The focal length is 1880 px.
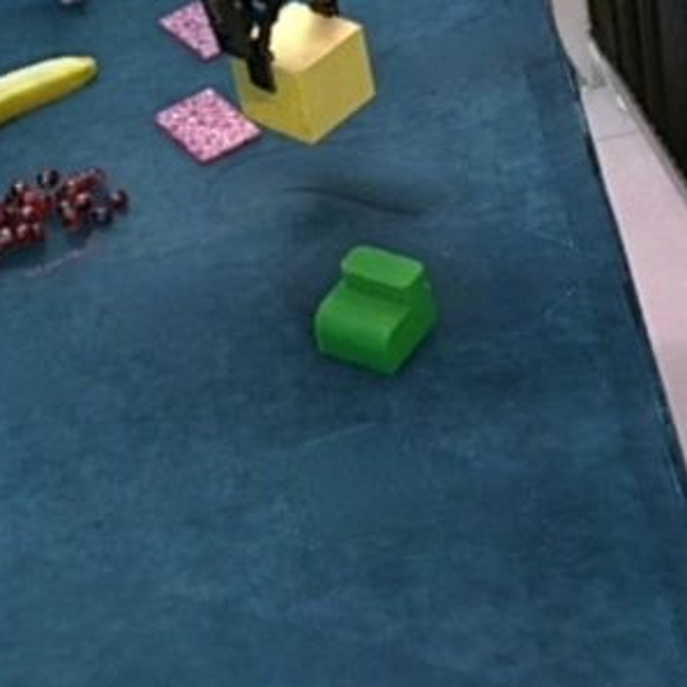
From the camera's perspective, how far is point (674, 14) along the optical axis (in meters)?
2.302

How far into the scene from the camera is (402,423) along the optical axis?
51.69 inches

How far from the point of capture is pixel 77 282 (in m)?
1.484

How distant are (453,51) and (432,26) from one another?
0.153ft

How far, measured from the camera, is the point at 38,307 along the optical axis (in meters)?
1.469

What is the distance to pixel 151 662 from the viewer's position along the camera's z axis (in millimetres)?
1197

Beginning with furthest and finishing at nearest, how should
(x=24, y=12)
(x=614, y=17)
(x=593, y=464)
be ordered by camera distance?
(x=614, y=17) → (x=24, y=12) → (x=593, y=464)

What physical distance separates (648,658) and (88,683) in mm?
347

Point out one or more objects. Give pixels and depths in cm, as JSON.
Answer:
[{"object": "green toy block", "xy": [370, 293], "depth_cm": 135.8}, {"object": "yellow cube", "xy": [342, 72], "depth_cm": 141.9}]

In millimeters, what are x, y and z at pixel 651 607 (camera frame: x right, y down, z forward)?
(187, 160, 1165)

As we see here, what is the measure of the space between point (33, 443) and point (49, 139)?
374 millimetres

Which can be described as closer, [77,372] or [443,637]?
[443,637]

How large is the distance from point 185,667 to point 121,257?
0.418 m

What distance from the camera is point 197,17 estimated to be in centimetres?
172.7

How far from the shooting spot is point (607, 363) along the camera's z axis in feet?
4.339

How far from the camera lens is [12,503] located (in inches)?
51.89

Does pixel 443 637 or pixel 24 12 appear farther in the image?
pixel 24 12

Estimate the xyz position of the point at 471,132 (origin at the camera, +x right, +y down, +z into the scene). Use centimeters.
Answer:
(10.5, -17.3, 153.9)
